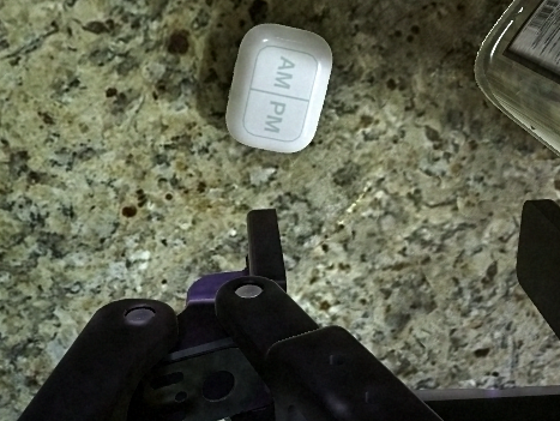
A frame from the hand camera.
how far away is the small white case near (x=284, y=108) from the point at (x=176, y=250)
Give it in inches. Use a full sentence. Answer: The segment joining the point at (x=176, y=250) and the small white case near (x=284, y=108) has a length of 4.0 inches.
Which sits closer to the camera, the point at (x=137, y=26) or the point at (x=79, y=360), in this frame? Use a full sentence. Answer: Out of the point at (x=137, y=26) and the point at (x=79, y=360), closest to the camera is the point at (x=79, y=360).
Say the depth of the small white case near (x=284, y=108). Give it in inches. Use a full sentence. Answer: The camera is separated from the small white case near (x=284, y=108) by 12.8 inches.
